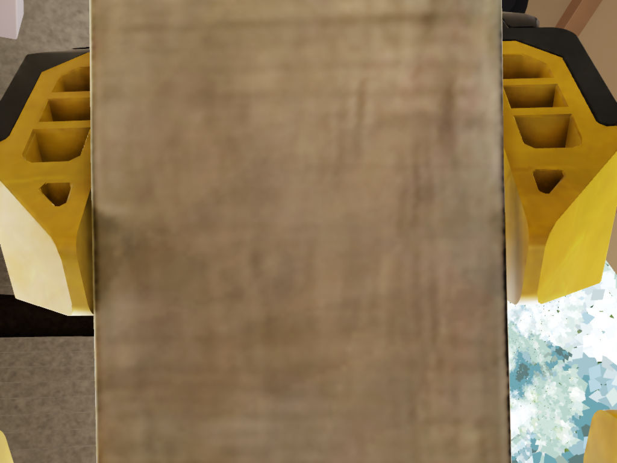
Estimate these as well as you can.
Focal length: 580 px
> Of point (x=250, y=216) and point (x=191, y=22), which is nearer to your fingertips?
Point (x=250, y=216).
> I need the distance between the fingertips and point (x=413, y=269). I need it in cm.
3.4 centimeters.
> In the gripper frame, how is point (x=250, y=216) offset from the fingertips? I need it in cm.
Left 0.7 centimeters, up 3.2 centimeters, forward 1.8 centimeters.
